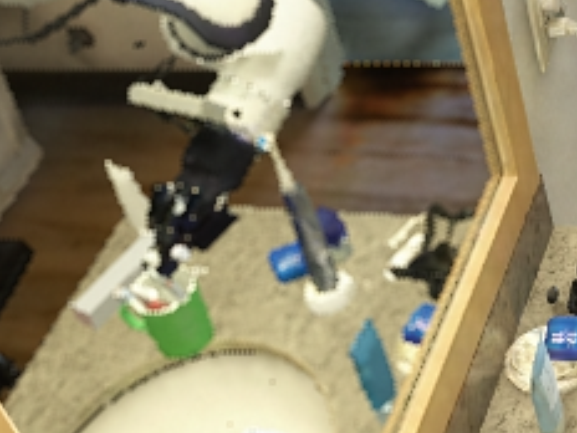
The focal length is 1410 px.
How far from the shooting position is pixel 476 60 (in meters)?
1.39

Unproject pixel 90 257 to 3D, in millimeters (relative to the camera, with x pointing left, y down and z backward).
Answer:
(117, 24, -834)

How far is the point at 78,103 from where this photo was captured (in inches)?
32.14

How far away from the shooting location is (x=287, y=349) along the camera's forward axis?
1068 millimetres

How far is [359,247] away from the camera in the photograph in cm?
117.7

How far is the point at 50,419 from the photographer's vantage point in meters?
0.81

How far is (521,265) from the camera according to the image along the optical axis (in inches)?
59.73

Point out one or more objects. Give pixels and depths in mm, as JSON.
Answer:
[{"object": "light blue tube", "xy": [538, 379], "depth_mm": 1324}]

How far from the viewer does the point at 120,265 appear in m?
0.86

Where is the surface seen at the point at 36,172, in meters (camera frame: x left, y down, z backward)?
(0.140, -0.024, -0.784)

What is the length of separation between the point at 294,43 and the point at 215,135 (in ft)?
0.44

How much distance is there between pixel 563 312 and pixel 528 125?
20.4 cm

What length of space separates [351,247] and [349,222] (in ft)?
0.07

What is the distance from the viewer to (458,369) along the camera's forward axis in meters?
1.36
